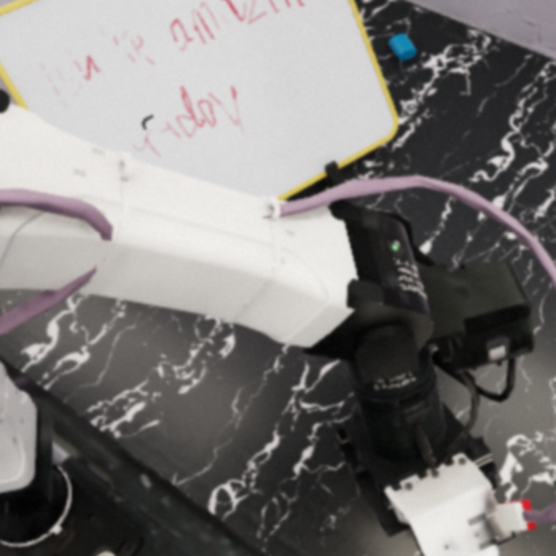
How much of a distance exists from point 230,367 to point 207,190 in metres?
0.389

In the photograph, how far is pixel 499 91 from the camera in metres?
0.858

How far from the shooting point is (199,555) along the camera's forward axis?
0.608 meters

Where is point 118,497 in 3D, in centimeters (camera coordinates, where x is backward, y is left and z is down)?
(-64.0, 14.1, 19.8)

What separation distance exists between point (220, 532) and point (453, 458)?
0.249 m

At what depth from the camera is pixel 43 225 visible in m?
0.271

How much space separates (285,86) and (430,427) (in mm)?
426

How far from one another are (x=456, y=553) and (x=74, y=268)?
27.5cm

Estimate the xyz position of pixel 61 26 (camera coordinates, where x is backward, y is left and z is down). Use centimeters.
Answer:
(-66.1, 19.5, -22.8)

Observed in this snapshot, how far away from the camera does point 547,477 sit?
1.965 ft

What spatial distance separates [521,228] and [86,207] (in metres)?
0.224

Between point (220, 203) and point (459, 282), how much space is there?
173 millimetres

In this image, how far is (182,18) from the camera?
694 millimetres

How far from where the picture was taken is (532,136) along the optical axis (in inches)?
32.02

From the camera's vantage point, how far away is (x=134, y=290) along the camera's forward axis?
0.320m

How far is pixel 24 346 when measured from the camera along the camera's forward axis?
73.3 centimetres

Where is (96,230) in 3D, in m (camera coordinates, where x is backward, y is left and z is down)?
(-0.280, 0.070, -0.018)

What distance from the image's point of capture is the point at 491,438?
624 mm
